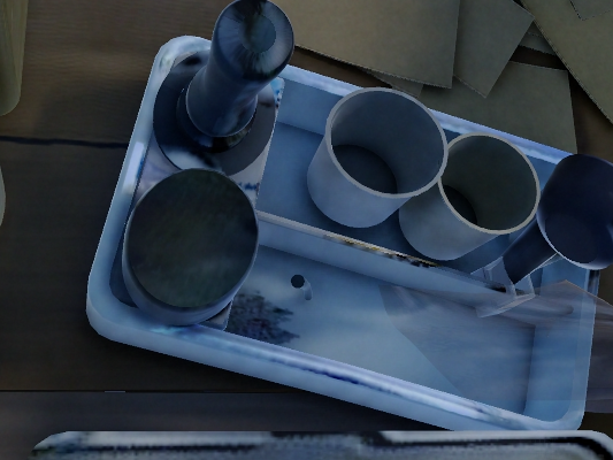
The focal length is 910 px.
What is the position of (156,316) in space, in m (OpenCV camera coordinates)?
(-0.065, 0.038, 0.395)

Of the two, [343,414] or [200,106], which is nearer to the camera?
[200,106]

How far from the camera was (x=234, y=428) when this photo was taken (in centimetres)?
45.0

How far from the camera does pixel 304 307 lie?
1.545 feet

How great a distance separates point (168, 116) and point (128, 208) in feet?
0.160

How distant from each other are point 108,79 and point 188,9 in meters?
0.064

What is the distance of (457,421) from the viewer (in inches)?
17.51

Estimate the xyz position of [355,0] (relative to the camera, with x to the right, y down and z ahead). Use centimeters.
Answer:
(2.9, -13.3, 53.0)

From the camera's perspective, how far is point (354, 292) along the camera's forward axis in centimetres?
48.0

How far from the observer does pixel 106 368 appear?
1.454 feet

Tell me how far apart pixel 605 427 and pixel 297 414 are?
0.571 feet

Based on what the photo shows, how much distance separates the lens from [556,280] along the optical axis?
495 mm

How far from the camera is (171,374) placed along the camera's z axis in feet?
1.477

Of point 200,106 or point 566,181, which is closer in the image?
point 566,181

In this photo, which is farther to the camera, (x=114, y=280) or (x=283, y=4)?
(x=283, y=4)

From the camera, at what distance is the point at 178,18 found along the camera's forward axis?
509 mm

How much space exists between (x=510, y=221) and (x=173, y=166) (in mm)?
172

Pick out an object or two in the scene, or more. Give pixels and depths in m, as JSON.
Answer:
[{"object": "black tamper", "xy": [220, 87], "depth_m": 0.381}, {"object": "black coffee leveller", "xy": [163, 267], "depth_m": 0.379}, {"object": "small grey container", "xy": [359, 189], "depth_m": 0.431}, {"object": "black scoop", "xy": [579, 216], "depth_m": 0.358}, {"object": "rectangular card", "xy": [597, 53], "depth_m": 0.570}]
